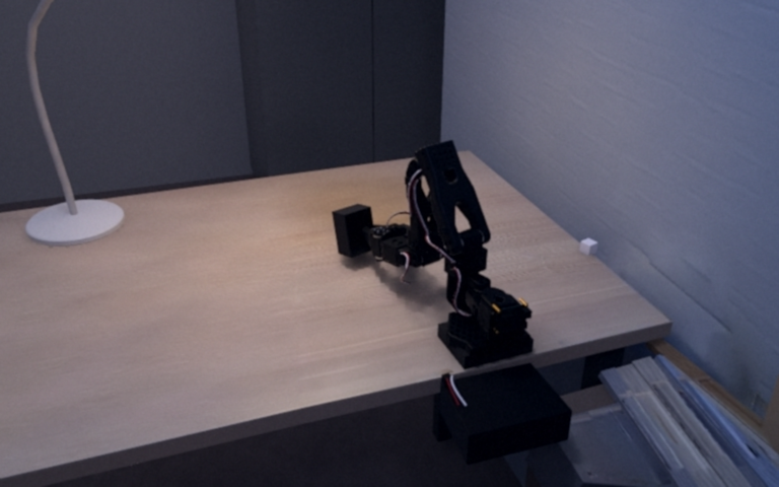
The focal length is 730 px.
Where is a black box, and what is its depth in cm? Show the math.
Position in the image: (354, 241)
Edge pixels: (350, 205), (358, 255)
Apparent span = √((358 - 350)² + (255 - 205)²) = 51 px
Real span ≈ 7.8 cm
Depth = focal length · real span / apparent span = 730 · 7.8 / 51 = 111.6 cm
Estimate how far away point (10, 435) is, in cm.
81.8
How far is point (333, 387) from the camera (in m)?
0.894
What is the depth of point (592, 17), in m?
1.196
